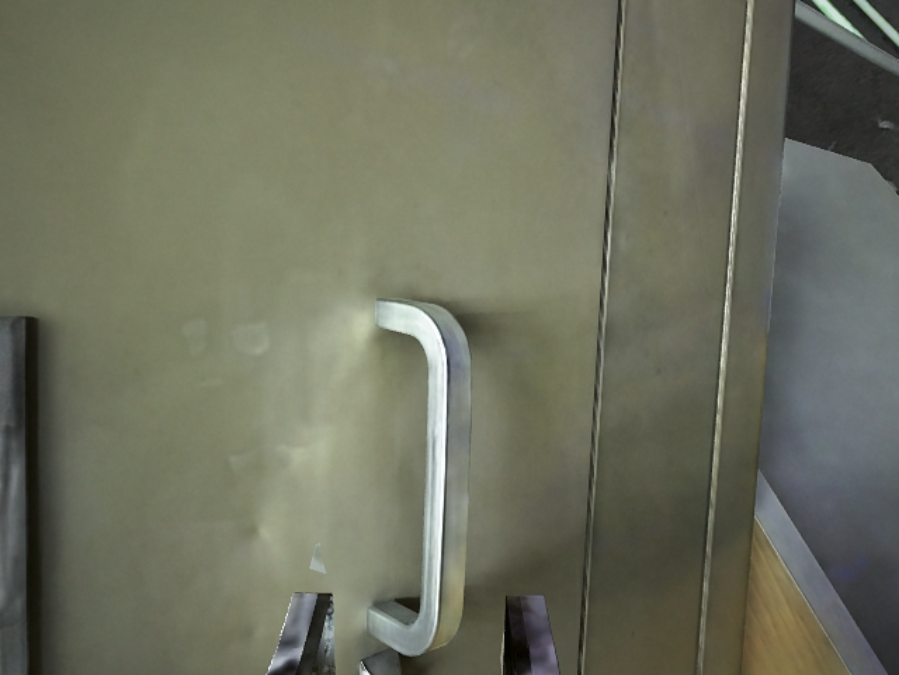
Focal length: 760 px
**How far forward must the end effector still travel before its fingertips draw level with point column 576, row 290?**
13.4 cm.

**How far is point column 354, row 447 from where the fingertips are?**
7.2 cm.

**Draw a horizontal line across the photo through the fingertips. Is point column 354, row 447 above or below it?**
Above.

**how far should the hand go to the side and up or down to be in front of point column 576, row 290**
4.9 cm to the right, 2.9 cm up.

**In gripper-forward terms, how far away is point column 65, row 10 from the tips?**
4.7 cm.

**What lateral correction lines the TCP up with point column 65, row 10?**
7.1 cm to the left.

